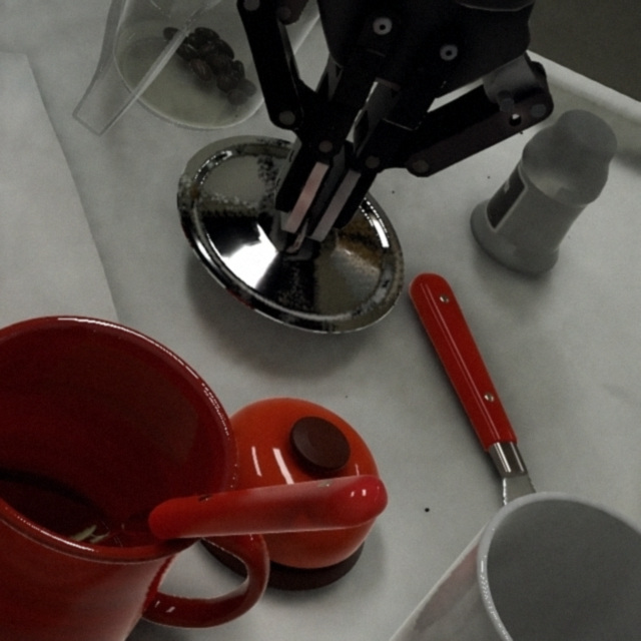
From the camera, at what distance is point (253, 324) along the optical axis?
0.705 meters

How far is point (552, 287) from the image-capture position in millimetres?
796

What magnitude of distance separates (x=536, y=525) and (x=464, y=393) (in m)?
0.144

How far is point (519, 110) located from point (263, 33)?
9.9cm

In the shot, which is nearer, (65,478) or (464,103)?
(65,478)

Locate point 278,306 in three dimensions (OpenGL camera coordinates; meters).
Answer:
(-0.016, 0.005, -0.678)

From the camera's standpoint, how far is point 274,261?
68.8 cm

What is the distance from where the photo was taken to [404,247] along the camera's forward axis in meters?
0.772

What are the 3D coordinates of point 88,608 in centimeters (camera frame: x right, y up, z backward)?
(-6.9, -8.6, -53.4)

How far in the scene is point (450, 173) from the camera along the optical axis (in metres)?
0.819

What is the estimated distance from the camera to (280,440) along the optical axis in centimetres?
61.9

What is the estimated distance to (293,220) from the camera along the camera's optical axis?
688 mm

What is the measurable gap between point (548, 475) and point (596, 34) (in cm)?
173.6

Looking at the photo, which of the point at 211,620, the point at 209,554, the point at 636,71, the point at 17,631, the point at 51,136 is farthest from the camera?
the point at 636,71

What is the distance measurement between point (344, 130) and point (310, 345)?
0.310ft

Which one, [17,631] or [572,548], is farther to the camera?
[572,548]

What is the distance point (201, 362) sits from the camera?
681 mm
